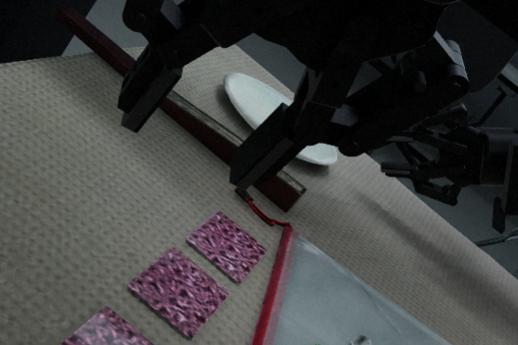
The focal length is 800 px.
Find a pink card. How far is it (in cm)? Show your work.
Pixel: (198, 302)
Edge pixels: (149, 265), (210, 316)
Span in pixels = √((210 − 149)² + (316 − 265)²) = 80 px
Real span ≈ 5.8 cm
Depth = focal length × real span / span in pixels = 800 × 5.8 / 80 = 58.0 cm
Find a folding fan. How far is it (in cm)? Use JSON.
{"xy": [210, 129], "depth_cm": 83.1}
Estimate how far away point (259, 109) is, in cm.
103.4
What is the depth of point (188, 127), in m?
0.837
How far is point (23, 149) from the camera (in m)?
0.608
